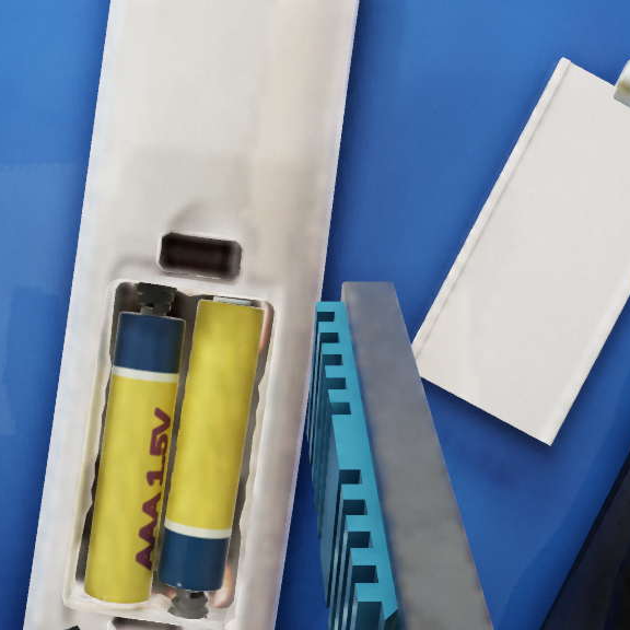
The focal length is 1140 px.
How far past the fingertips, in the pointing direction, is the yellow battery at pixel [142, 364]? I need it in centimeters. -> 2.4 centimeters.
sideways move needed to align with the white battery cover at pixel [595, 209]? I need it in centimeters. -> Right: 7.1 centimeters.
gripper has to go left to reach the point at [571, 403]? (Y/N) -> N.
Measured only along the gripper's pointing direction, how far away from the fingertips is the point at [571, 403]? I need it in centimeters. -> 3.0 centimeters.
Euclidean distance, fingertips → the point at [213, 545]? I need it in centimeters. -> 4.4 centimeters.
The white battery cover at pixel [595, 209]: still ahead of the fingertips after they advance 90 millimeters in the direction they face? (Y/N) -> N.
